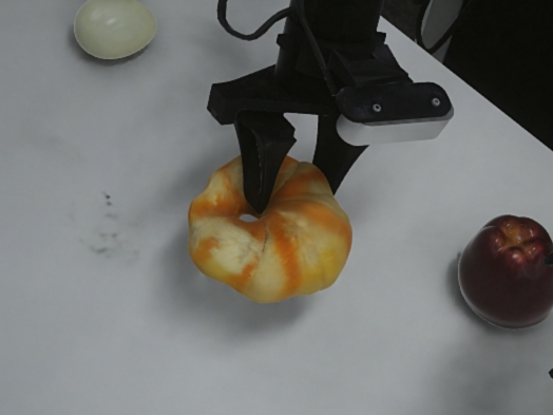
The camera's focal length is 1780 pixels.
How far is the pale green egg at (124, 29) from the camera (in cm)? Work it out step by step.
Physical size ≈ 6.1 cm
Opposite edges: (73, 29), (155, 29)
Size in the image = 155 - 73 = 82 px
Depth = focal length × physical size / size in the image = 1780 × 6.1 / 82 = 132.4 cm
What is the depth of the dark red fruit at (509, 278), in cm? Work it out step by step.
Physical size ≈ 8.6 cm
Opposite edges: (509, 214), (509, 329)
Size in the image = 329 - 214 = 115 px
Depth = focal length × physical size / size in the image = 1780 × 8.6 / 115 = 133.1 cm
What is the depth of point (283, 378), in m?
1.244
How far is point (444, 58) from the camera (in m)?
1.818
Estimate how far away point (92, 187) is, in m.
1.295
